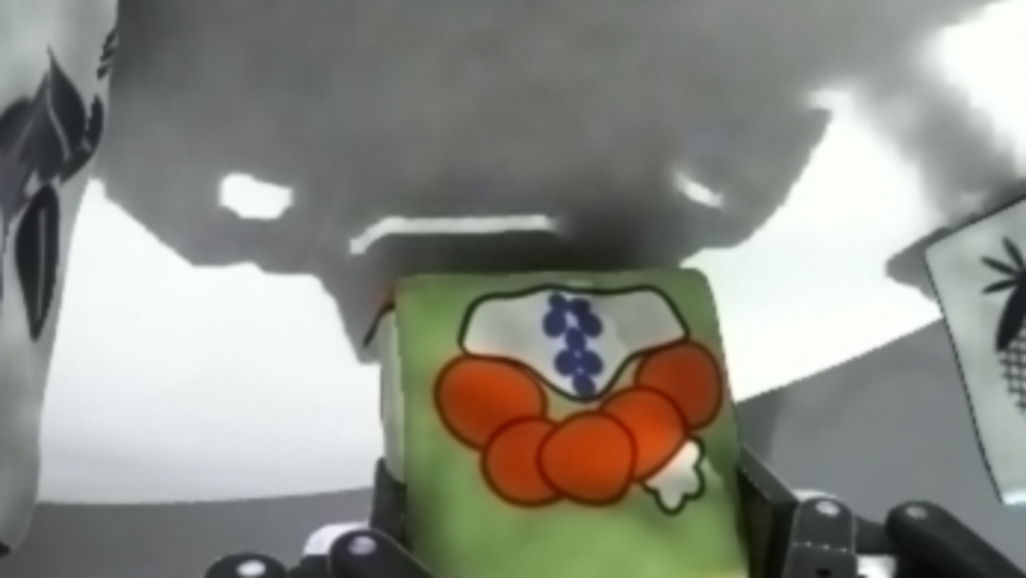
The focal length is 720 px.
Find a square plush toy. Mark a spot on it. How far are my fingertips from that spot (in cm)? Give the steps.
Where the fingertips would meet: at (557, 468), depth ≈ 17.2 cm
Square plush toy: at (502, 440), depth ≈ 14.6 cm
Ahead = object depth - fingertip depth = 14.6 - 17.2 = -2.6 cm
Right of the fingertips ≈ -1.6 cm
Down from the fingertips ≈ -0.9 cm
Total distance = √(ahead² + right² + down²) = √((-2.6)² + (-1.6)² + (-0.9)²) = 3.2 cm
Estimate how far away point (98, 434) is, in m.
0.34
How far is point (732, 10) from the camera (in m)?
0.10
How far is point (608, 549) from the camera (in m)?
0.14
